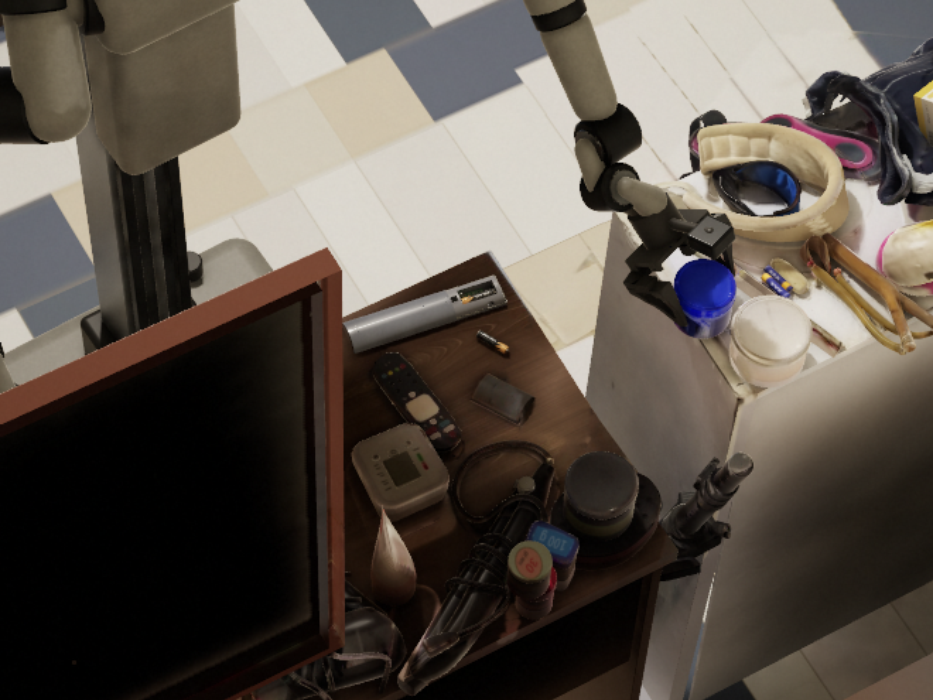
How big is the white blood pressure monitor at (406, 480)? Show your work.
Physical size ≈ 10.8 cm
Endpoints: (382, 433), (421, 509)
Apparent size = √((421 − 382)² + (509 − 433)²) = 85 px
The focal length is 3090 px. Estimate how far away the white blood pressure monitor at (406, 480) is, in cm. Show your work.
Distance from the camera = focal length × physical size ÷ apparent size = 3090 × 10.8 ÷ 85 = 392.6 cm
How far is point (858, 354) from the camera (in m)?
3.780
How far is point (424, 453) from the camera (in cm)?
372.4
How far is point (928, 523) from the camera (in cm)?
439.5
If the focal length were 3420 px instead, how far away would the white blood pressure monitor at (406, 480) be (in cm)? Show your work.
Distance from the camera = focal length × physical size ÷ apparent size = 3420 × 10.8 ÷ 85 = 434.5 cm
